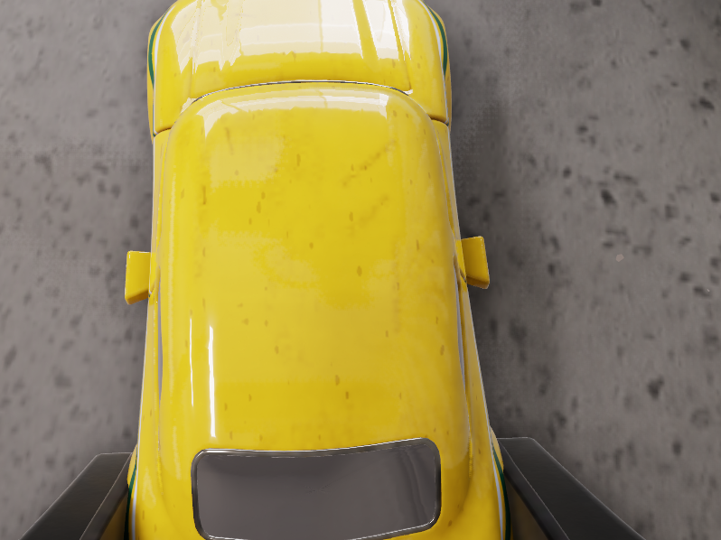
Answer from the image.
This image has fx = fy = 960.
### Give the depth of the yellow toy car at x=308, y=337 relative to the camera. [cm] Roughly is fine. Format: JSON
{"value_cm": 10}

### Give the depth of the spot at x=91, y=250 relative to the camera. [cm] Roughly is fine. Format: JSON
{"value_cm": 15}

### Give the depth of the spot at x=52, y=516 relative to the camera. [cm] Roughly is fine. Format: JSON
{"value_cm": 10}

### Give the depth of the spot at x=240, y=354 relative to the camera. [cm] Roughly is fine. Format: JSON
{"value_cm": 10}

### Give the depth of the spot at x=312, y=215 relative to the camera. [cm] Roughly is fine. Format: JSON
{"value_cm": 10}

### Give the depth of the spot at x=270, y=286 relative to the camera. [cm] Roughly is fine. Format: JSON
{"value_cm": 10}

